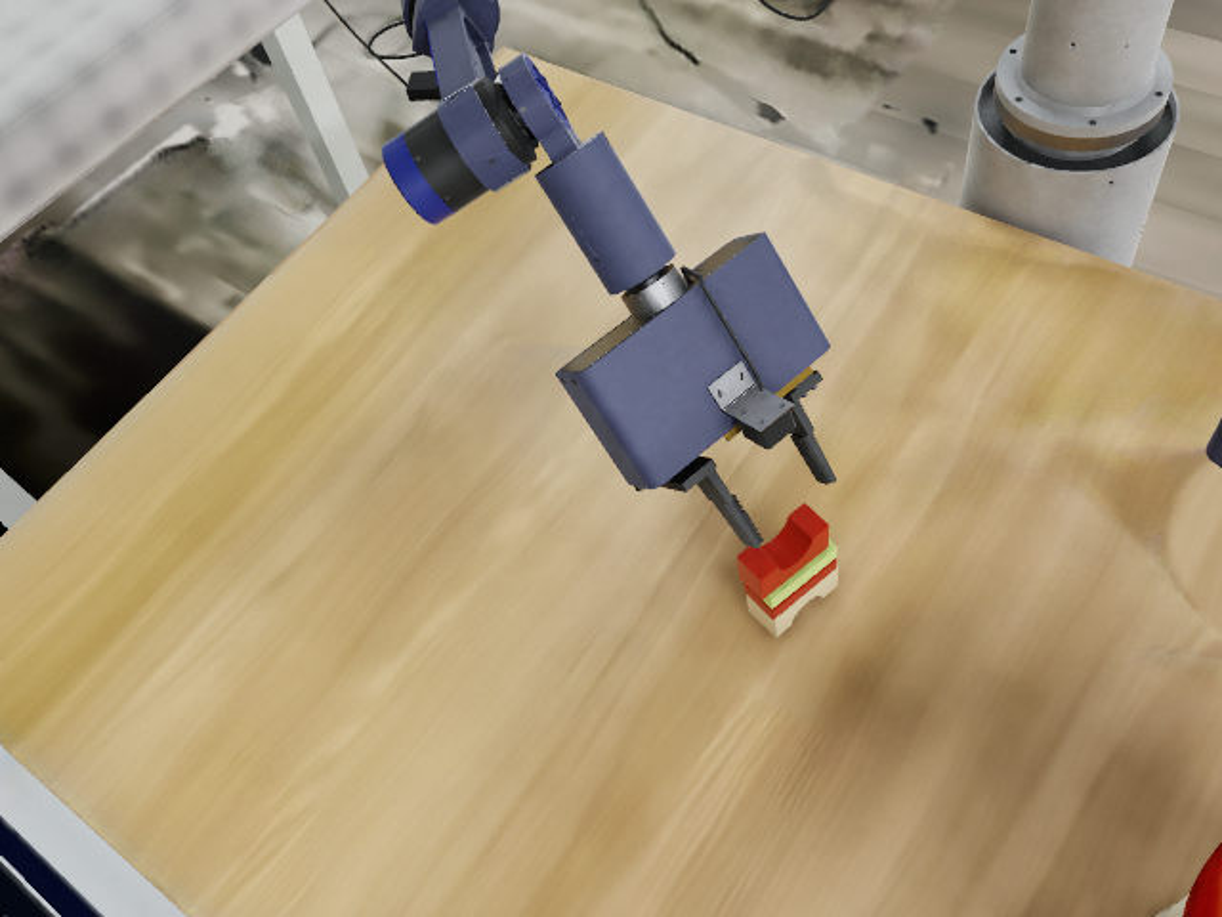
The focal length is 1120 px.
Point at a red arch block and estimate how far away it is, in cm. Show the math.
Pixel: (810, 533)
Edge pixels: (744, 582), (822, 519)
Size in the image = sqrt((822 - 744)**2 + (582 - 519)**2) = 100 px
Physical size ~ 6.6 cm
Distance = focal length * physical size / size in the image = 1120 * 6.6 / 100 = 73.9 cm
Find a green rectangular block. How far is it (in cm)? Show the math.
Pixel: (774, 602)
Edge pixels: (769, 605), (836, 545)
Size in the image = sqrt((836 - 769)**2 + (605 - 545)**2) = 90 px
Physical size ~ 6.2 cm
Distance = focal length * physical size / size in the image = 1120 * 6.2 / 90 = 77.2 cm
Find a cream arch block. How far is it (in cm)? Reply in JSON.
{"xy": [820, 591], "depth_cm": 79.0}
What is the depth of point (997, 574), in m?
0.795
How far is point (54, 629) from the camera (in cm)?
88.7
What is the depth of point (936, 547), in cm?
81.4
